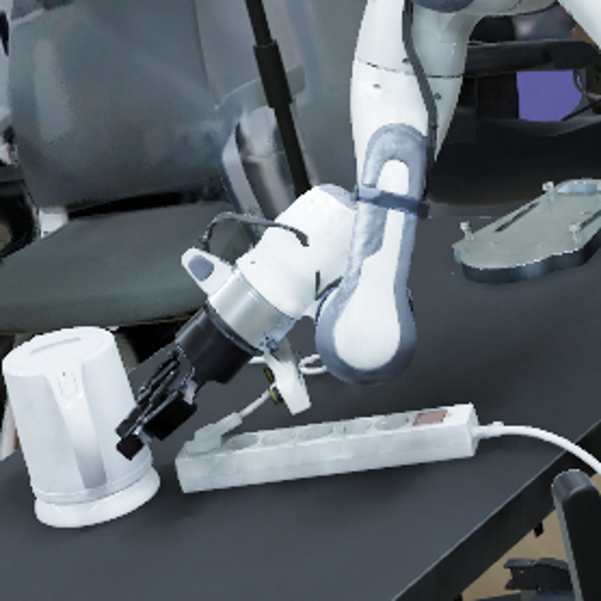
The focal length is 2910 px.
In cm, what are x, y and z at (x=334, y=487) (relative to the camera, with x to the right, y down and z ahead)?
(3.5, 19.5, 303.7)

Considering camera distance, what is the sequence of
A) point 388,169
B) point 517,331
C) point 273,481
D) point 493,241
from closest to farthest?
point 388,169, point 273,481, point 517,331, point 493,241

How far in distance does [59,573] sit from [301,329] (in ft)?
2.004

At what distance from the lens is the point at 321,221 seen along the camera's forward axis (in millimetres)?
2932

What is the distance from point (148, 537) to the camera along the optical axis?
3.031m

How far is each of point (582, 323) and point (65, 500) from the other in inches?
24.94

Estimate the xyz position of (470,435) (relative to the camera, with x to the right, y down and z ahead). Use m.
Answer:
(0.176, 0.140, 3.018)

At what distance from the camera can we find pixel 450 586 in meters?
2.832

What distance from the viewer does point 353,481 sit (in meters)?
3.041

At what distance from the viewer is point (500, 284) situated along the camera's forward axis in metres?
3.479

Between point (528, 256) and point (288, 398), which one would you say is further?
point (528, 256)

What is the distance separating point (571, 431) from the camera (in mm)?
3027

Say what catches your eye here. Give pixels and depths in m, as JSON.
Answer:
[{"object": "white electric kettle", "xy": [57, 442], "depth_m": 3.071}, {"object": "white power strip", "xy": [450, 426], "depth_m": 3.016}]

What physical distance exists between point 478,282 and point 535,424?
46.0 centimetres

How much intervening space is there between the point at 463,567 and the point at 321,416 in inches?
16.71

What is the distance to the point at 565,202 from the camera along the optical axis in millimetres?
3634

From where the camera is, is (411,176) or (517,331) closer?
(411,176)

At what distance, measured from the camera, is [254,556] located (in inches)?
115.11
